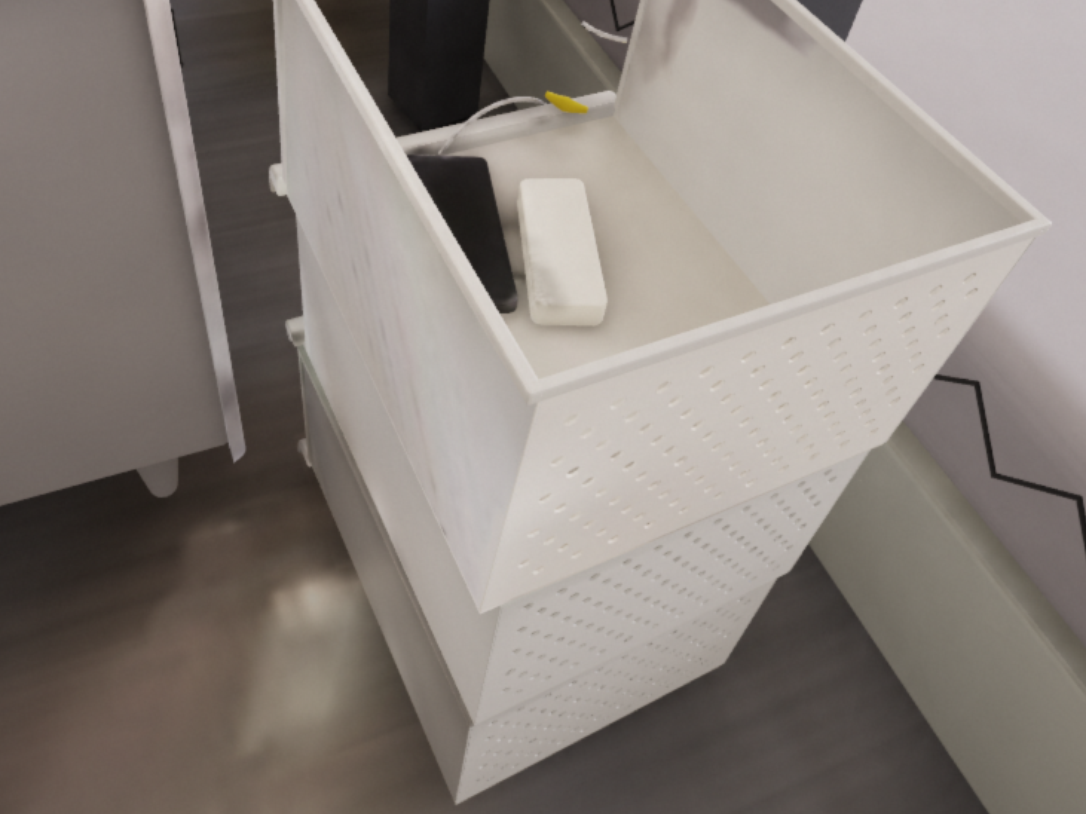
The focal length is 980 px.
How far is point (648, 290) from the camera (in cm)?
77.7
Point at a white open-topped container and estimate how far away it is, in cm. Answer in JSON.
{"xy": [791, 150], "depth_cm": 71.8}
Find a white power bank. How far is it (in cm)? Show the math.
Position in the image: (557, 253)
Edge pixels: (523, 256), (596, 247)
Span in pixels = sqrt((596 - 523)^2 + (256 - 247)^2) = 74 px
Actual span ≈ 5.8 cm
Depth = focal length * actual span / span in pixels = 980 * 5.8 / 74 = 76.8 cm
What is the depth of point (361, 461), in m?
0.873
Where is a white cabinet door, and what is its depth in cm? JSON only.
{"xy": [158, 11], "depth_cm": 66.4}
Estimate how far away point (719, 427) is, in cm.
54.5
